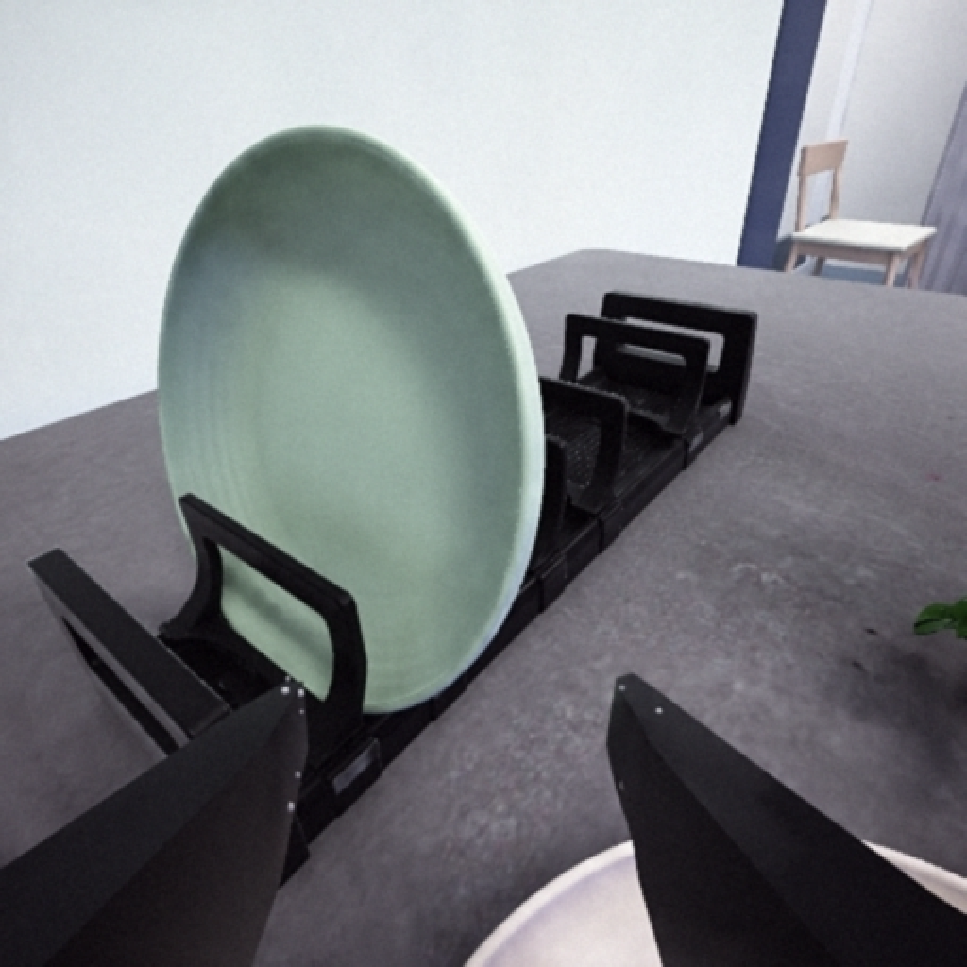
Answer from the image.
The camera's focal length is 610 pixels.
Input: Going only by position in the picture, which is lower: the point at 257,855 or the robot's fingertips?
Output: The point at 257,855
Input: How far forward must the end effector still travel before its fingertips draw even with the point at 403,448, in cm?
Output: 14.5 cm
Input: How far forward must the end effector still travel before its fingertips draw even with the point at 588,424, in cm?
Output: 35.4 cm
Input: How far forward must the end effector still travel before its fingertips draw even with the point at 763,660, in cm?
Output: 16.2 cm
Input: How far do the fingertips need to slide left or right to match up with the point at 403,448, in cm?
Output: 2.6 cm left
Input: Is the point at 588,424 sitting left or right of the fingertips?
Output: Right
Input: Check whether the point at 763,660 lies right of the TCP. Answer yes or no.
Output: Yes
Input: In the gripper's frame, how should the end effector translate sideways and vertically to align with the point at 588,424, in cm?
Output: 7.6 cm right, 2.8 cm down
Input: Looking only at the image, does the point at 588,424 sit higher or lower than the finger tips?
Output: Higher
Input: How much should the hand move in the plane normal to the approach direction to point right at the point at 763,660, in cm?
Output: 12.2 cm right, 9.4 cm down
